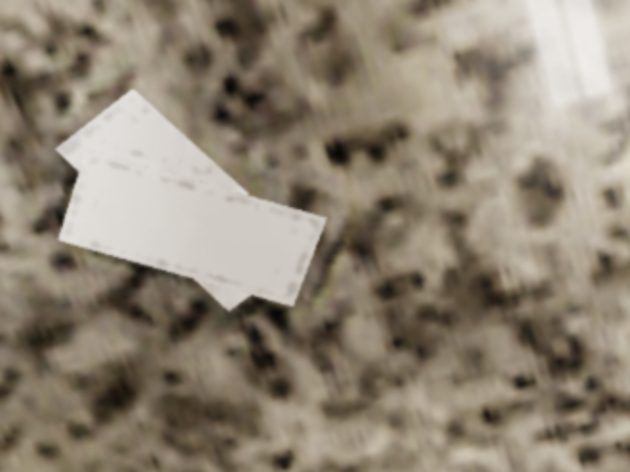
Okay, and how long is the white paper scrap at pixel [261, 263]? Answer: That's around 26mm.
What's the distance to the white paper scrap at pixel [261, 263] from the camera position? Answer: Looks like 143mm.
